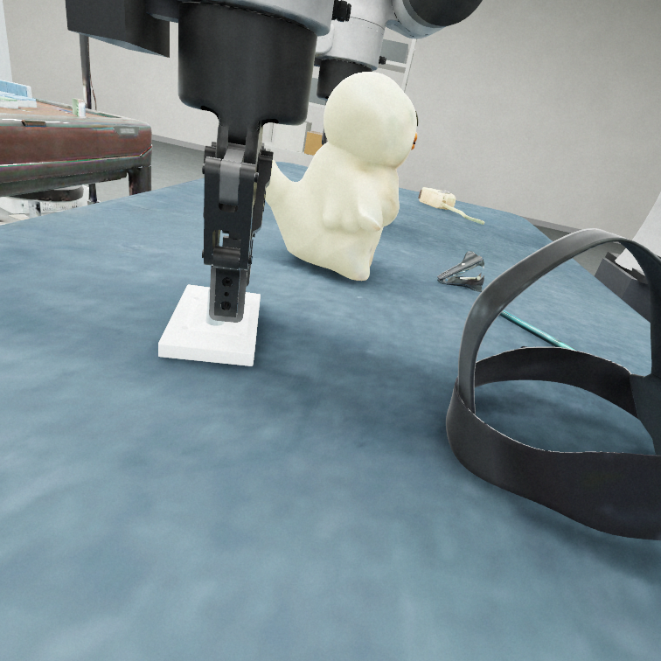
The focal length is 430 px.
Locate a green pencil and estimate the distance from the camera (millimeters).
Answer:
[505,314], 455 millimeters

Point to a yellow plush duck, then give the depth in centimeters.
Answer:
(371,121), 40.2 centimeters

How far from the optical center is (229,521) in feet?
0.59

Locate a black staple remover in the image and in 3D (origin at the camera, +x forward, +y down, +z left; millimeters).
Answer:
[477,281], at (530, -59, -180)

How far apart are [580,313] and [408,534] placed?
1.449 feet

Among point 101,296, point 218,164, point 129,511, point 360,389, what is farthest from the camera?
point 101,296

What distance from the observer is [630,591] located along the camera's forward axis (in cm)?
18.8

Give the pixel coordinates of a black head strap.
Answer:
(623, 509)

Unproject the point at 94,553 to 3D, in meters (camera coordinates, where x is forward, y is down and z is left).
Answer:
(0.159, 0.082, 0.086)

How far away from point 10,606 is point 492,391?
288mm

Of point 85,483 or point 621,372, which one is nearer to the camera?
point 85,483

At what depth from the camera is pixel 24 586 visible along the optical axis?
0.14 meters

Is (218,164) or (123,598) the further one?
(218,164)

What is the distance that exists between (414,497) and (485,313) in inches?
3.81

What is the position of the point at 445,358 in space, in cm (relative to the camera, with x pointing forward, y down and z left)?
(35.0, 2.3, -9.3)

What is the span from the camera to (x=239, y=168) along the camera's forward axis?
8.39 inches

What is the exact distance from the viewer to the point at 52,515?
16.9 cm

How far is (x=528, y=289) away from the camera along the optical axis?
0.57m

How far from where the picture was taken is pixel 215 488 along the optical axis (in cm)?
19.5

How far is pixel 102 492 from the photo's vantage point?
182mm

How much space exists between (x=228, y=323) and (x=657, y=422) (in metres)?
0.28
